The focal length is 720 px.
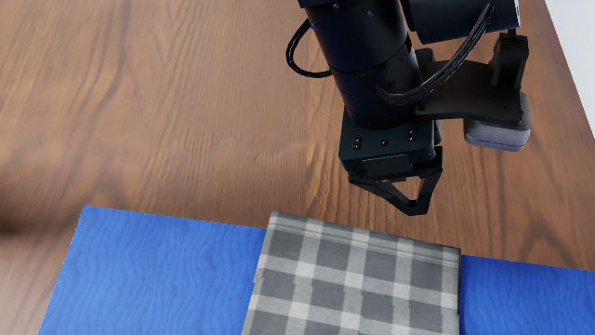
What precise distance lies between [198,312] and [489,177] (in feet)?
1.385

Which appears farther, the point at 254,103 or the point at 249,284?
the point at 254,103

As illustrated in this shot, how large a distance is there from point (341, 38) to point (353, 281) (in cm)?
22.3

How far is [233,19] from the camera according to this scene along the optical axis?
983 millimetres

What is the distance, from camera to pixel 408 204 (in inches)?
21.84

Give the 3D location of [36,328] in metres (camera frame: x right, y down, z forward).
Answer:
(-0.238, 0.146, 0.654)

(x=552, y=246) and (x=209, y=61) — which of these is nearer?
(x=552, y=246)

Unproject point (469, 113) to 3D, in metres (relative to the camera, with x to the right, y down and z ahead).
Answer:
(0.113, -0.036, 0.472)

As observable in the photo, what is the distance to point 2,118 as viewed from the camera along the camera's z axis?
2.685 ft

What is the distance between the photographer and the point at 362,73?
0.458 m

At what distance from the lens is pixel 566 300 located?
602 mm

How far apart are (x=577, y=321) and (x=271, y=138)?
0.397 meters

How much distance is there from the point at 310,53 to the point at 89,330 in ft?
1.722

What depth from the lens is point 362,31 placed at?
434 millimetres

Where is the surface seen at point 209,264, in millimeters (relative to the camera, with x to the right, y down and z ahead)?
(-72, 80, 589)

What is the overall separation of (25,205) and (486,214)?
0.496m

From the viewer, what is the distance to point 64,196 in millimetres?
755

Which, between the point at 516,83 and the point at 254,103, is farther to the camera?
the point at 254,103

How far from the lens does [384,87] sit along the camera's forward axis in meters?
0.467

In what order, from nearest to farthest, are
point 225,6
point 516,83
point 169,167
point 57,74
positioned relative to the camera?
point 516,83
point 169,167
point 57,74
point 225,6

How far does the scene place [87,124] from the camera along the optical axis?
2.712 ft

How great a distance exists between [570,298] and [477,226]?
191mm

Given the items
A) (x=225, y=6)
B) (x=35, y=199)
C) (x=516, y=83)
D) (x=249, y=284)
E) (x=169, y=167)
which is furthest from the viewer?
(x=225, y=6)
